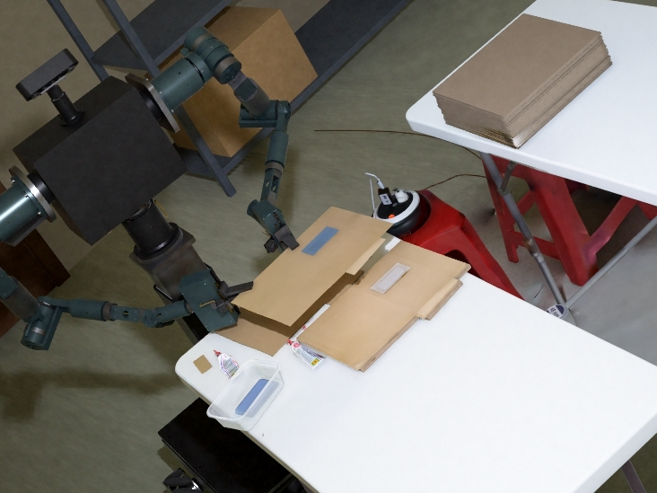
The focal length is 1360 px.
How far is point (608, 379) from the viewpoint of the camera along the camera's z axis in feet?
8.626

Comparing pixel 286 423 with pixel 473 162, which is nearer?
pixel 286 423

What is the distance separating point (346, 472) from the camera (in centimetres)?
277.2

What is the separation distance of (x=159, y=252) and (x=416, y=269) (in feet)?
2.305

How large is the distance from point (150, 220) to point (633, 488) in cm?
136.3

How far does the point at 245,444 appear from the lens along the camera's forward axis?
12.591ft

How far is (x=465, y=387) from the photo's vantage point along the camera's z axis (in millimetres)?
2804

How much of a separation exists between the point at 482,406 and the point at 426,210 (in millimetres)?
1228

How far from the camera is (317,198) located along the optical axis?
5.244 meters

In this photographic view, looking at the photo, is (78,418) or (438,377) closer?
(438,377)

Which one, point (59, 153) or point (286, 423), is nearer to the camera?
point (286, 423)

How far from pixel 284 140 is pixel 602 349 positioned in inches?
50.86

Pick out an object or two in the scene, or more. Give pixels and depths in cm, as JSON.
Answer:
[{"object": "gray metal pole", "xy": [508, 200], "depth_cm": 377.6}, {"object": "white glue tube", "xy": [297, 349], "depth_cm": 314.7}, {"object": "flat brown cardboard", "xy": [342, 252], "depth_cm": 321.5}, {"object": "clear plastic box", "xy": [252, 371], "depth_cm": 315.0}]

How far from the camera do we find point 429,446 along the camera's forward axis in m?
2.717

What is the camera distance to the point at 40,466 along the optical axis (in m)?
4.714

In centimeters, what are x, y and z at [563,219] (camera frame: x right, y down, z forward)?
(69.5, -8.0, 401.8)

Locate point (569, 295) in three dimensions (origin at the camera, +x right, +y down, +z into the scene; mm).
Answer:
(728, 149, 4101)

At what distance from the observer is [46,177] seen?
3.246m
